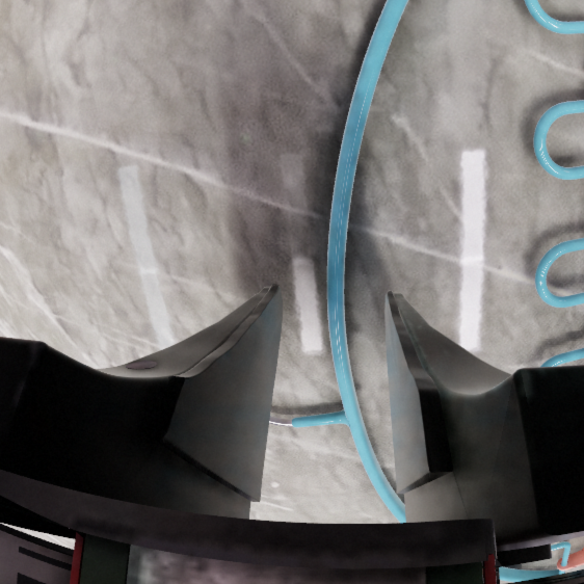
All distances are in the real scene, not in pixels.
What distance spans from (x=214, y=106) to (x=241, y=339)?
0.08 metres

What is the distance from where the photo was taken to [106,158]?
0.477ft

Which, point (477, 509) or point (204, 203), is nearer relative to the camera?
point (477, 509)

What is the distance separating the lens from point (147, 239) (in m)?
0.16

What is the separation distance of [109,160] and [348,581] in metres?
0.15

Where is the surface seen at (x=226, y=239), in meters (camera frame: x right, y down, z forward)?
(-0.023, -0.018, 0.154)

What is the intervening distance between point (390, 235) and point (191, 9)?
3.93 inches

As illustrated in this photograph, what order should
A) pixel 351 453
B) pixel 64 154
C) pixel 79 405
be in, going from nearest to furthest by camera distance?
pixel 79 405 < pixel 64 154 < pixel 351 453

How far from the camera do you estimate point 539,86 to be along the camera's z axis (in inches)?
4.57

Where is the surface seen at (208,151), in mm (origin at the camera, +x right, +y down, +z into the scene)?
(-28, -46, 140)

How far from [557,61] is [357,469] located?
0.622 ft

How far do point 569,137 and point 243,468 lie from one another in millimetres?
142

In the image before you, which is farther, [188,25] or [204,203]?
[204,203]

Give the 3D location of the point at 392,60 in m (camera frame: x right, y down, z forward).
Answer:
(0.029, -0.070, 0.120)

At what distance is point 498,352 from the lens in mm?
163

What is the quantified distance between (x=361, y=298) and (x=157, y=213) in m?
0.08

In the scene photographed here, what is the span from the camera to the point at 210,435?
0.08 m

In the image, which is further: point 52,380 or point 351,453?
point 351,453

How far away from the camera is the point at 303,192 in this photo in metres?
0.14

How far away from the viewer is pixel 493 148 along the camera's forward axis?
5.03 inches

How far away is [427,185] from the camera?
0.448ft

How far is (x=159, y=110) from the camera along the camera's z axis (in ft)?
0.45

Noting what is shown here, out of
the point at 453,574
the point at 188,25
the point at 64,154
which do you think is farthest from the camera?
the point at 64,154
